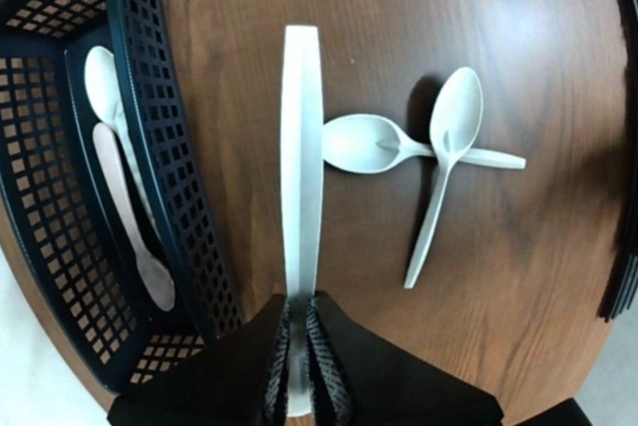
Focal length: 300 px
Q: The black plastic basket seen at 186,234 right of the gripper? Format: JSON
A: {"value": false}
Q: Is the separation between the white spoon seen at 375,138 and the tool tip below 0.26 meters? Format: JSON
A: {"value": true}
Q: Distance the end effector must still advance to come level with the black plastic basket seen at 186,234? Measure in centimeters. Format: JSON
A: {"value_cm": 5.5}
